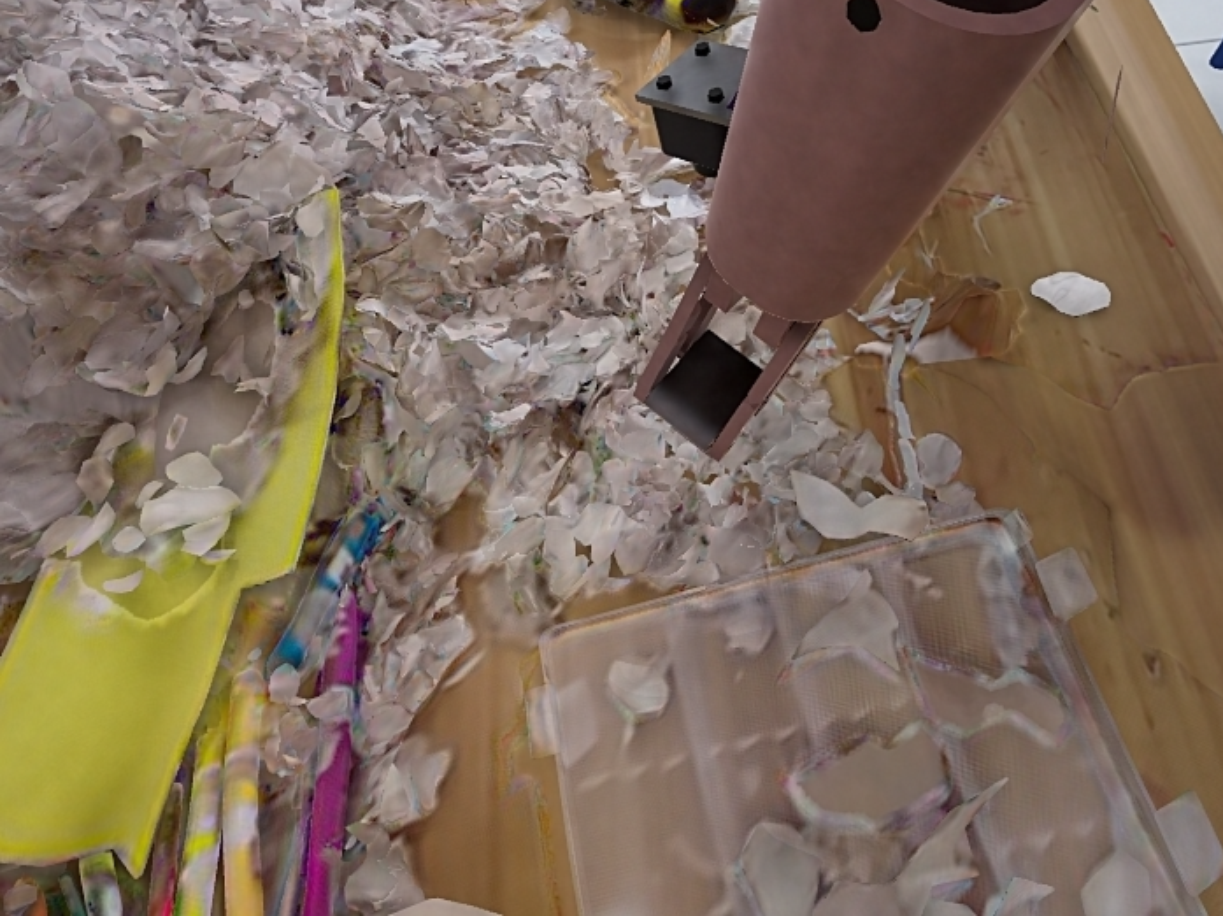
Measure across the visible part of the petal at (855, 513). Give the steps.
Real size ≈ 4.8 cm
Opposite edges: (796, 500), (923, 529)
Size in pixels = √((923 − 796)² + (529 − 500)²) = 130 px
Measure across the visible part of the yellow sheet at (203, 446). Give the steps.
Real size ≈ 24.5 cm
Opposite edges: (43, 866), (297, 202)
Size in pixels = √((297 − 43)² + (866 − 202)²) = 711 px
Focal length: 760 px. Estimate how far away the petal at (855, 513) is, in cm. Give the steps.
Distance from the camera = focal length × real size / size in pixels = 760 × 4.8 / 130 = 28.1 cm
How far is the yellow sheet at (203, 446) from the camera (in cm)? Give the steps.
Distance from the camera = focal length × real size / size in pixels = 760 × 24.5 / 711 = 26.2 cm
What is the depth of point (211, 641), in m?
0.28
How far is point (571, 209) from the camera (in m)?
0.35
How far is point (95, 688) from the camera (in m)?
0.27
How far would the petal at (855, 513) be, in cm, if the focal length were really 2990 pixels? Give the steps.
Distance from the camera = focal length × real size / size in pixels = 2990 × 4.8 / 130 = 110.4 cm
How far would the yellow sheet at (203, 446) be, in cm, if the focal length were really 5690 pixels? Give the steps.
Distance from the camera = focal length × real size / size in pixels = 5690 × 24.5 / 711 = 196.1 cm
